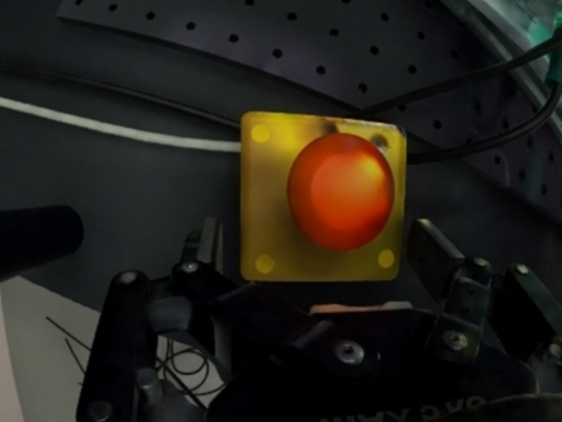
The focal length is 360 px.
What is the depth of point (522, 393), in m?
0.06
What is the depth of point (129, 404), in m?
0.06
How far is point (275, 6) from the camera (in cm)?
17.7
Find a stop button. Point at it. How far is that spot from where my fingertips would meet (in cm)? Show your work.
Where the fingertips would meet: pixel (315, 224), depth ≈ 16.7 cm
Stop button: pixel (355, 194), depth ≈ 11.0 cm
Forward = object depth − fingertip depth = 11.0 − 16.7 = -5.7 cm
Right of the fingertips ≈ 0.2 cm
Down from the fingertips ≈ -0.9 cm
Total distance = √(forward² + right² + down²) = √((-5.7)² + 0.2² + (-0.9)²) = 5.8 cm
